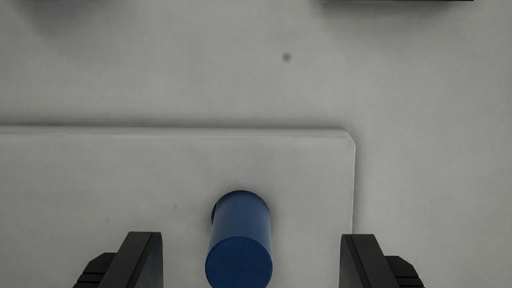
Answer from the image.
Please say if the surface at (191,244) is on the left or right of the tool.
=> left
How far would my fingertips travel in a straight line to get to the blue peg? [millimeters] Leave out the unit.
=> 17
In this wrist-cam shot, is the surface at (95,21) on the left or the right side of the fingers?
=> left
What's the horizontal offset of the surface at (463,285) from the tool tip in this view? [millimeters]
=> right by 66
What distance separates the surface at (95,21) from the camera? [millimeters] Leave out the unit.
=> 200
